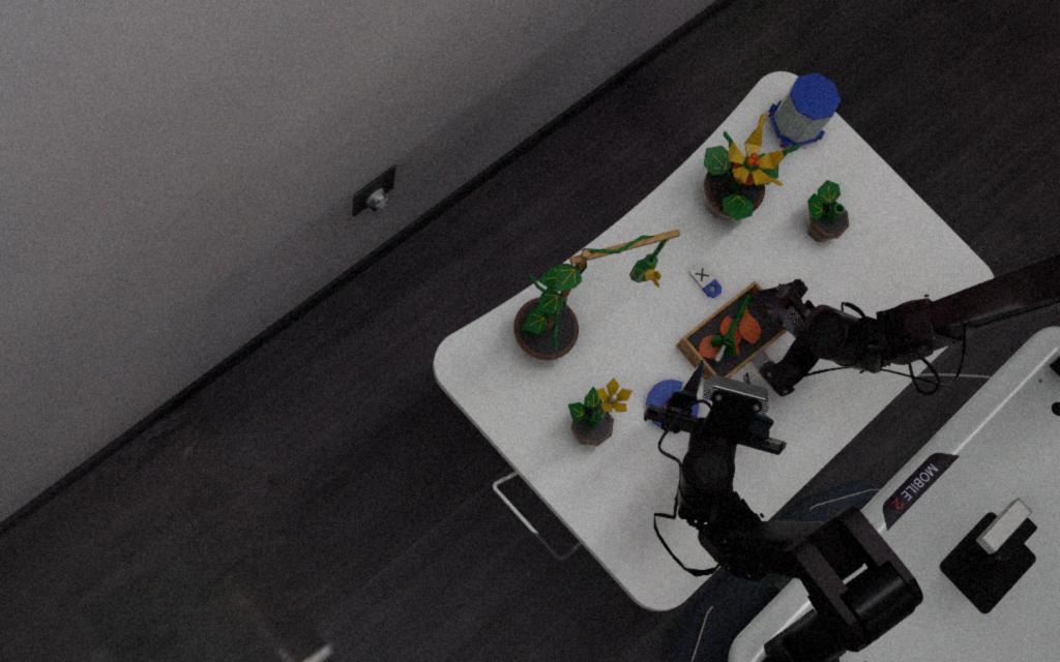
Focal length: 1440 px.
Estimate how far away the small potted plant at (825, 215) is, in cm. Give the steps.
True size: about 8.1 cm
Edges: (822, 184), (829, 240)
Apparent size = sqrt((829 - 822)^2 + (240 - 184)^2) = 56 px
Distance = focal length * true size / apparent size = 1440 * 8.1 / 56 = 208.3 cm
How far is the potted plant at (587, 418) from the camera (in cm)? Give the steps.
True size: about 6.4 cm
Edges: (578, 402), (602, 443)
Apparent size = sqrt((602 - 578)^2 + (443 - 402)^2) = 48 px
Distance = focal length * true size / apparent size = 1440 * 6.4 / 48 = 192.0 cm
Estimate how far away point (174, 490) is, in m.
2.46
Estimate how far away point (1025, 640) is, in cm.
182.5
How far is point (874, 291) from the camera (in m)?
2.04
